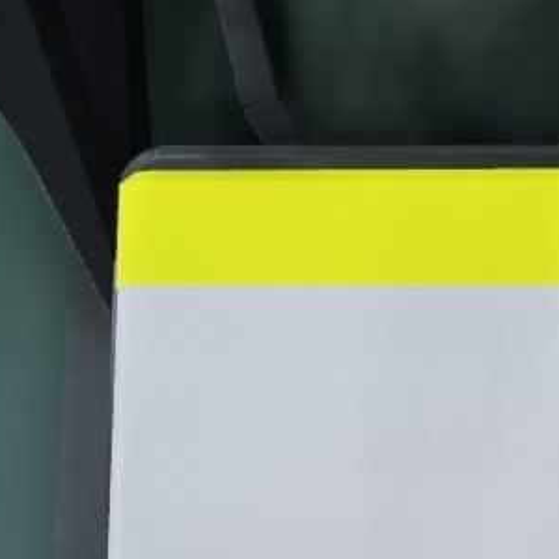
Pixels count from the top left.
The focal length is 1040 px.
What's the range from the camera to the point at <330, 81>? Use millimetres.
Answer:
172 millimetres
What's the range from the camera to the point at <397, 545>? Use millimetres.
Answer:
104 millimetres
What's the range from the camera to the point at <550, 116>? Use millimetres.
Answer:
166 millimetres
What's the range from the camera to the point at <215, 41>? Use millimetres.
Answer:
176 millimetres
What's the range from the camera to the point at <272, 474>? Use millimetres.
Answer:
107 millimetres
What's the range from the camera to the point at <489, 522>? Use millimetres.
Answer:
103 millimetres
